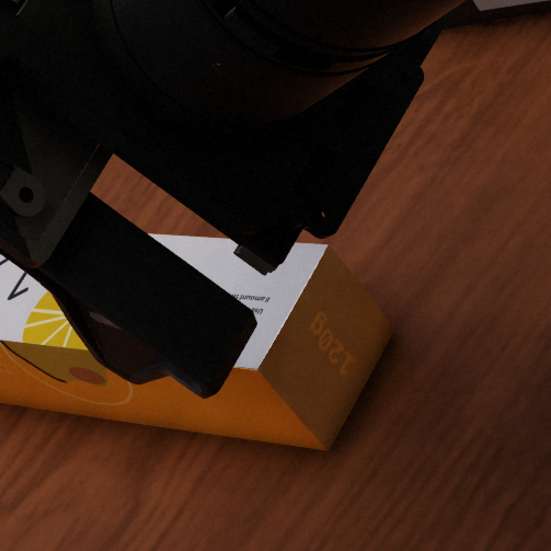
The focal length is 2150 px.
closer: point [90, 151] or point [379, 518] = Point [90, 151]
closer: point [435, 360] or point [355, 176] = Point [355, 176]
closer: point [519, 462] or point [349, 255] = Point [519, 462]
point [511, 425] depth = 22 inches
